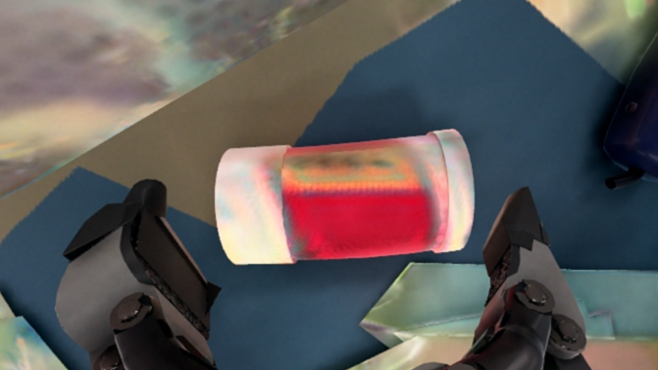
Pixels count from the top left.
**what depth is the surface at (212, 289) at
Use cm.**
12.1 cm.

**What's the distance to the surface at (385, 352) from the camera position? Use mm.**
155 mm.

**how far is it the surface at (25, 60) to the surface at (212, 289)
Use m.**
0.095 m.

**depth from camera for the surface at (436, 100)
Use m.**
0.146 m.

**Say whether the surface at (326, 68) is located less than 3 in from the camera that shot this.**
No.

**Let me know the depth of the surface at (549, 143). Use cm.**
14.7 cm.

